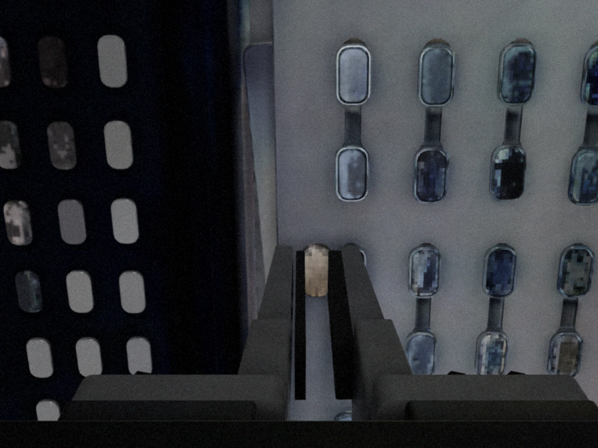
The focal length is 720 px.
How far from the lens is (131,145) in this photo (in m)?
0.198

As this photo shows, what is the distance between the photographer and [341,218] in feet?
0.636

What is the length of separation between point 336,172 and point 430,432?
0.117 meters

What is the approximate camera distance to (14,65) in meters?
0.192

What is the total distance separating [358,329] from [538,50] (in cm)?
9.6

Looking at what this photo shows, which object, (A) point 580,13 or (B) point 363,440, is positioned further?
(A) point 580,13

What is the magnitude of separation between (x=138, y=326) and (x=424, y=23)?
0.118m

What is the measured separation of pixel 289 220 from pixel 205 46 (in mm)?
50

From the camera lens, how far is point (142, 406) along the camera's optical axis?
0.286 feet

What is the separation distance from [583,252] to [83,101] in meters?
0.140

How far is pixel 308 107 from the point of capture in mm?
184

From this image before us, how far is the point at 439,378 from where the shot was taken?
9.3 centimetres

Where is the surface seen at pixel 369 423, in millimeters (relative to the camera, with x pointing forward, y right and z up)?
(79, 8, -22)

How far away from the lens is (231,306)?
21.1cm

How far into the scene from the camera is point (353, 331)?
13.1cm

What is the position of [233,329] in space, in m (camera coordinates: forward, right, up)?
(0.213, -0.019, -0.031)

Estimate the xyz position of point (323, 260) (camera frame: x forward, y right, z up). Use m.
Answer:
(0.170, 0.006, -0.009)

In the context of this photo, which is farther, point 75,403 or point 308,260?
point 308,260

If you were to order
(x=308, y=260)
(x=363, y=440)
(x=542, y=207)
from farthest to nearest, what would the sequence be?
(x=542, y=207) > (x=308, y=260) > (x=363, y=440)

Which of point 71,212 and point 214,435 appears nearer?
point 214,435

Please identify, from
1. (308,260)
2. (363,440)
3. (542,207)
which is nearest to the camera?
(363,440)

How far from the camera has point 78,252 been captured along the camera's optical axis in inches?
8.21

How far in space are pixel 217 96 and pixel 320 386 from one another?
0.289 feet
